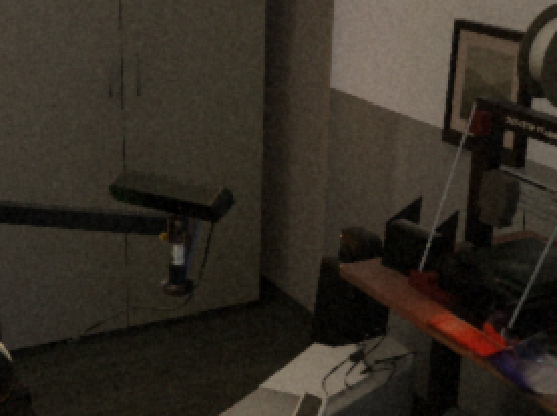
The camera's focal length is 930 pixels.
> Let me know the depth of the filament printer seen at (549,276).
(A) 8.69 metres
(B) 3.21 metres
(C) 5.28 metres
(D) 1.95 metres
D
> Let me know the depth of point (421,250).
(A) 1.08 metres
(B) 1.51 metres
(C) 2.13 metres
C
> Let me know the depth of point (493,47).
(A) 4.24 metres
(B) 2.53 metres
B
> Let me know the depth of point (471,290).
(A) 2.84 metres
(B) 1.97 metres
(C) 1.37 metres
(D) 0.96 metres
B
